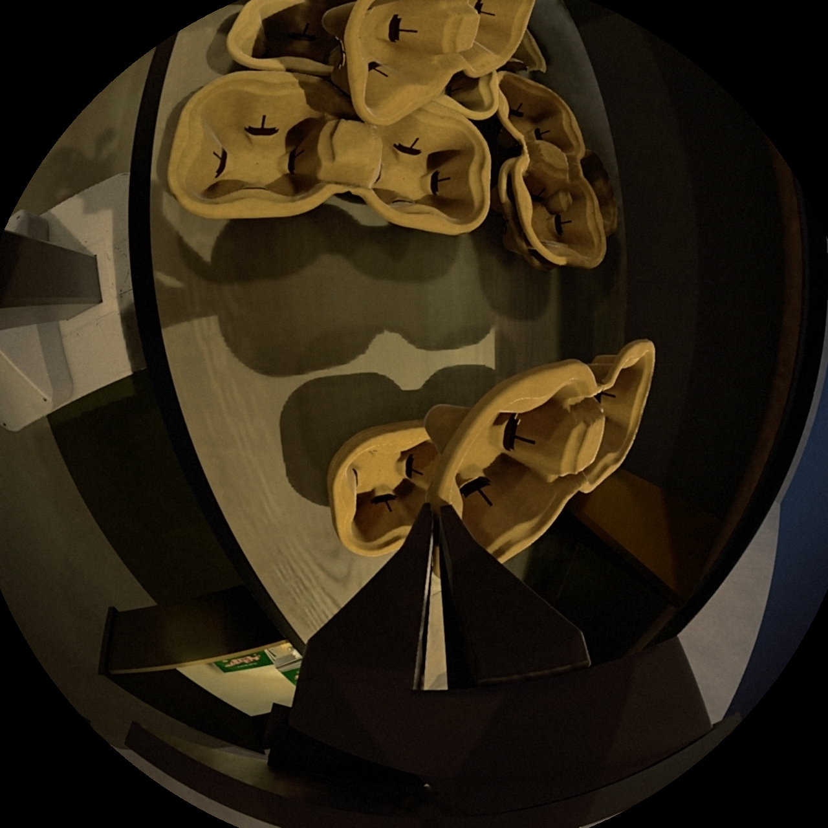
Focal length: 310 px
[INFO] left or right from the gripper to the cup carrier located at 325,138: Left.
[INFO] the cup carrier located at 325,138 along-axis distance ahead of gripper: 10.1 centimetres.
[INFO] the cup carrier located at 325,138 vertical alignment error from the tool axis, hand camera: Up 17.5 centimetres.
